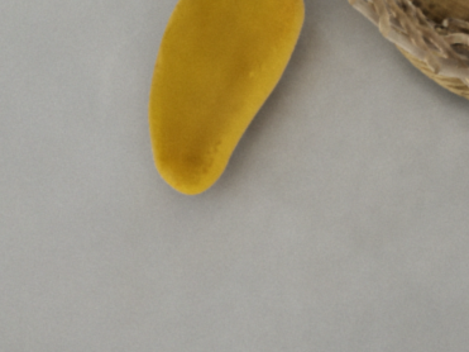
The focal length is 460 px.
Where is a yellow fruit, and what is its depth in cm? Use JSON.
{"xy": [240, 44], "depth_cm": 21.1}
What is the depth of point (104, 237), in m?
0.271
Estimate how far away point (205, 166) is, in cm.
22.3
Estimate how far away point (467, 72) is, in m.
0.165
